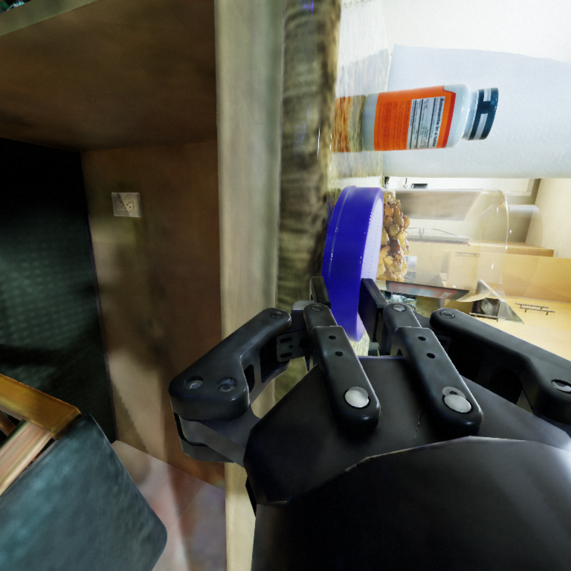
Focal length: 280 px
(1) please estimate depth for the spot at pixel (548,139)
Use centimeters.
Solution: 36.5 centimeters
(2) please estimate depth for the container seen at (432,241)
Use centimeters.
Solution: 29.4 centimeters
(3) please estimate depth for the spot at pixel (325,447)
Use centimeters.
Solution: 6.8 centimeters
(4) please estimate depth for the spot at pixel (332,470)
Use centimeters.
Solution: 6.3 centimeters
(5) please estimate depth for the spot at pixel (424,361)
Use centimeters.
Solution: 8.7 centimeters
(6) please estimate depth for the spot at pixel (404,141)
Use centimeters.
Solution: 26.1 centimeters
